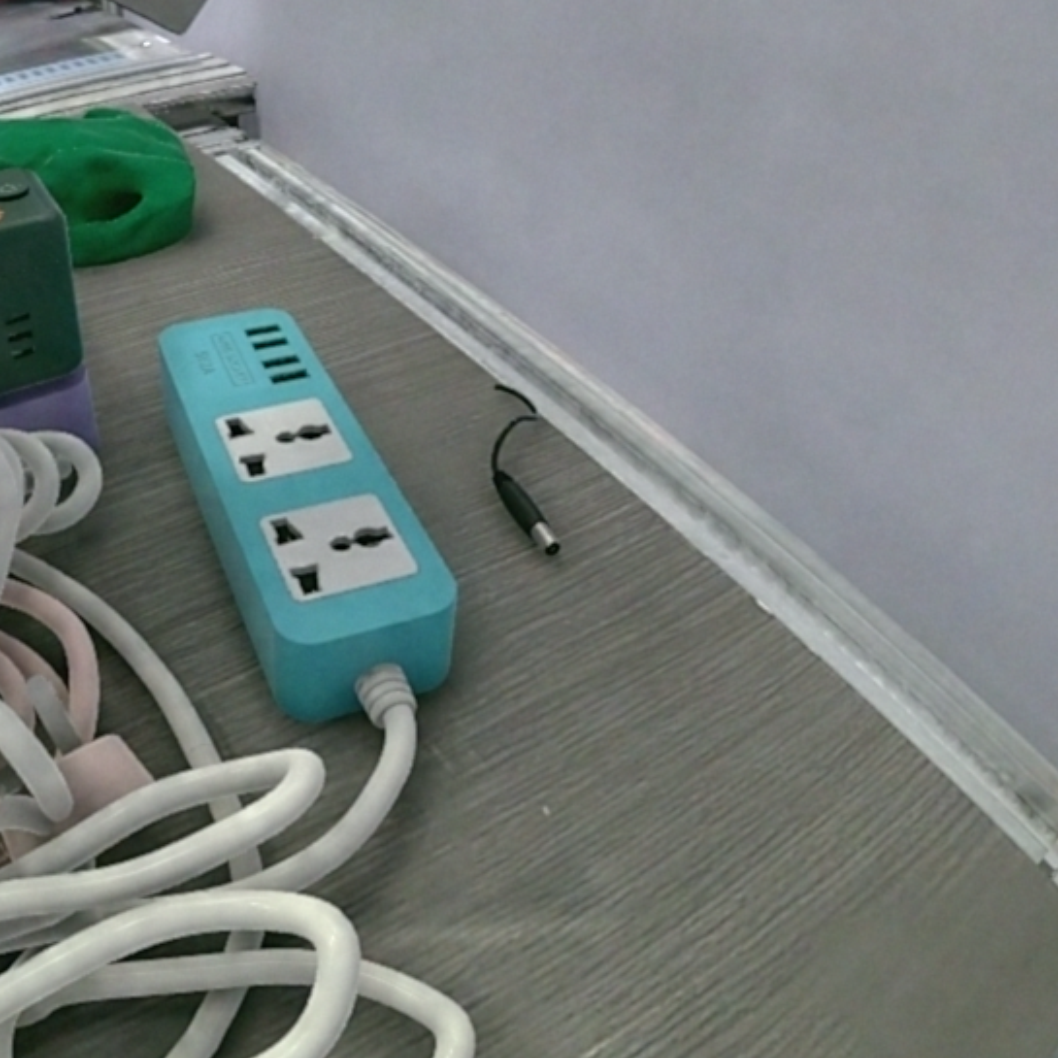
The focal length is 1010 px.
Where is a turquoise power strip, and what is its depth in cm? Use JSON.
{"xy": [296, 575], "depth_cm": 26.3}
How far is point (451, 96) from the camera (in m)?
0.492
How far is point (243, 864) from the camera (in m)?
0.224
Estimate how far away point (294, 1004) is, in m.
0.207
